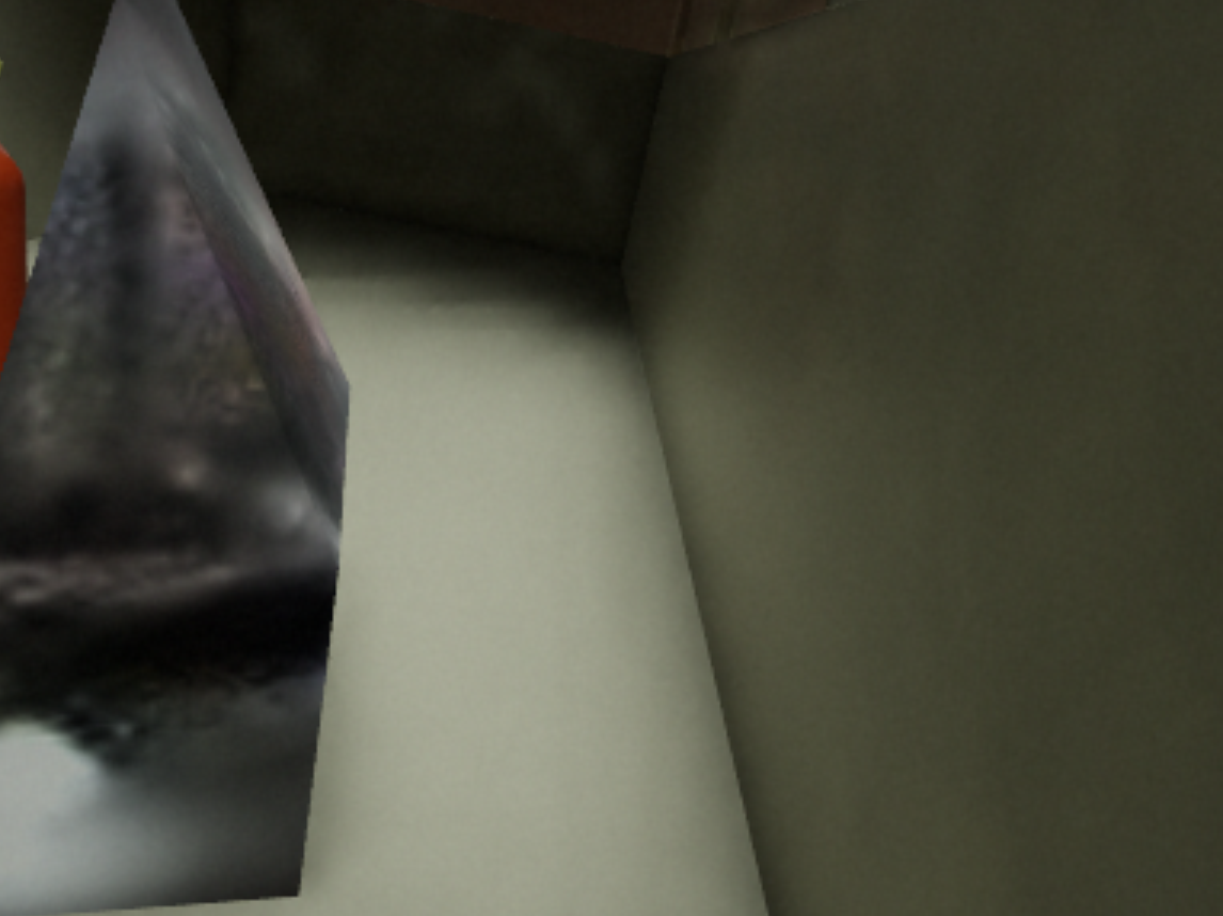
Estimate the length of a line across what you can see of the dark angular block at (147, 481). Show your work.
True size ≈ 15.0 cm
Endpoints: (121, 909), (177, 3)
Size in the image = √((177 − 121)² + (909 − 3)²) = 908 px
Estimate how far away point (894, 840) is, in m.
0.105
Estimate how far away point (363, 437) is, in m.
0.274
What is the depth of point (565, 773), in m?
0.158
